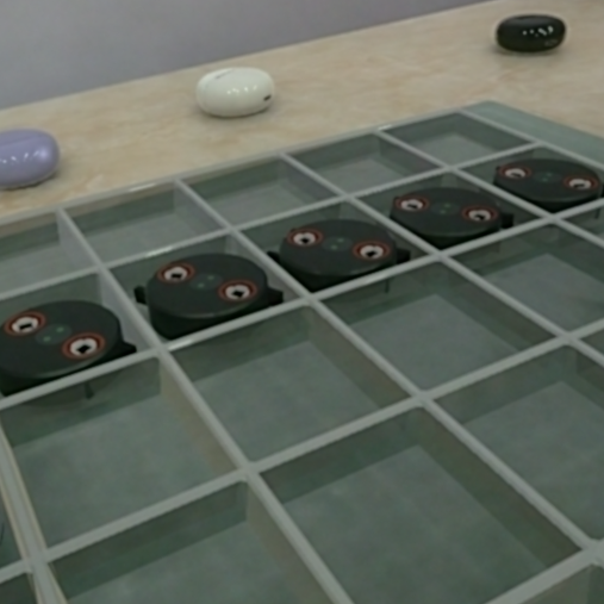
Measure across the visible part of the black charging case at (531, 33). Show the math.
Actual size ~ 4.9 cm
Endpoints: (494, 33), (567, 33)
Size in pixels = 567 - 494 = 73 px
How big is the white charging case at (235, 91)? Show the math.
Actual size ~ 4.9 cm
Endpoints: (196, 91), (274, 91)
Size in pixels = 274 - 196 = 78 px
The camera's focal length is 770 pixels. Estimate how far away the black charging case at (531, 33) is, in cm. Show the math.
Distance from the camera = focal length * actual size / size in pixels = 770 * 4.9 / 73 = 51.7 cm
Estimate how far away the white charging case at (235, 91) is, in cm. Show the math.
Distance from the camera = focal length * actual size / size in pixels = 770 * 4.9 / 78 = 48.4 cm
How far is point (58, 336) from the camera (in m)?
0.256
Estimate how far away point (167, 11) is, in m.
0.584
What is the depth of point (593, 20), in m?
0.622
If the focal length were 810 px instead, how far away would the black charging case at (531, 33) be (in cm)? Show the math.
Distance from the camera = focal length * actual size / size in pixels = 810 * 4.9 / 73 = 54.4 cm
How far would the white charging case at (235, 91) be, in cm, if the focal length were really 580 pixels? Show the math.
Distance from the camera = focal length * actual size / size in pixels = 580 * 4.9 / 78 = 36.4 cm
